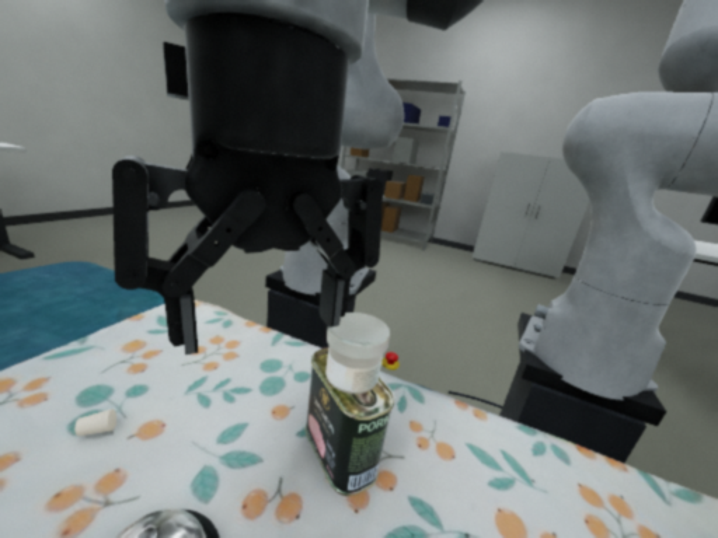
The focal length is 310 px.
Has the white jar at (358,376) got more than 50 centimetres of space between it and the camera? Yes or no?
No
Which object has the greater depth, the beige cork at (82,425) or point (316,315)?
Between the beige cork at (82,425) and point (316,315), the more distant from the lens is point (316,315).
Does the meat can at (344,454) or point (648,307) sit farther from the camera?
Out of the meat can at (344,454) and point (648,307), the one further from the camera is point (648,307).
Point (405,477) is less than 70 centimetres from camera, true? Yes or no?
Yes
